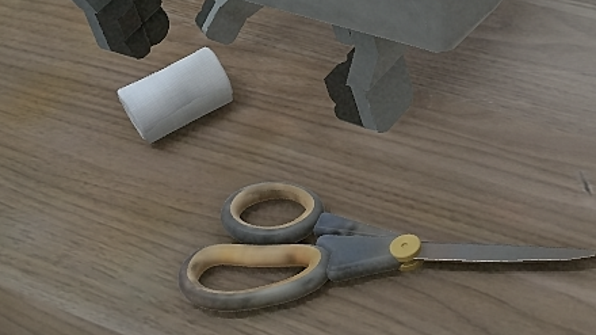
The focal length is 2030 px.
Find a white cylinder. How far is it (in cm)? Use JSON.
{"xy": [199, 95], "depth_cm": 105.9}
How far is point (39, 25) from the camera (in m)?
1.18
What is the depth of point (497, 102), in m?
1.02
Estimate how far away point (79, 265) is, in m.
1.01
